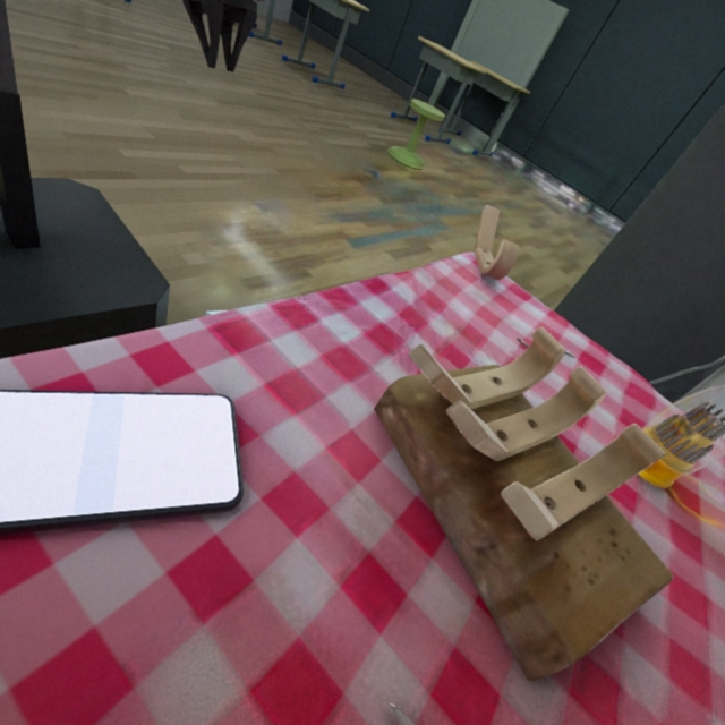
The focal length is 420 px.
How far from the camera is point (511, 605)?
233 mm

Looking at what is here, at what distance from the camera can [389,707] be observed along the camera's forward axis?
0.621ft

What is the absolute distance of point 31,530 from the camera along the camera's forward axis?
19.1 centimetres

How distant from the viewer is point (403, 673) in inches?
8.22

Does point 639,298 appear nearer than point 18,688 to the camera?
No

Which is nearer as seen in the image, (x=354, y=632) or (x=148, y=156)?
(x=354, y=632)

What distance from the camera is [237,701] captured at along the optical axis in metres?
0.177

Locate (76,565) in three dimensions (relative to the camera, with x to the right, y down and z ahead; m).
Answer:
(-0.128, 0.091, 0.190)

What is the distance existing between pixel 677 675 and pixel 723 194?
3.504ft

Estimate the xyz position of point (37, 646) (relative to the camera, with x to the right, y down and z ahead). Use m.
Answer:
(-0.128, 0.112, 0.167)

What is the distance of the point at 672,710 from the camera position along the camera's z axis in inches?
9.67

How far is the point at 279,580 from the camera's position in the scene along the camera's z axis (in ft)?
0.709

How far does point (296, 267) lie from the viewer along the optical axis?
1.882 metres

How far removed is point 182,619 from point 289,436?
0.117 m

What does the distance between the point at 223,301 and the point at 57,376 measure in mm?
1357

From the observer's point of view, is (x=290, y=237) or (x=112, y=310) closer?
(x=112, y=310)

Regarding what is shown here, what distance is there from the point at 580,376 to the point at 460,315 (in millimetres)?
204
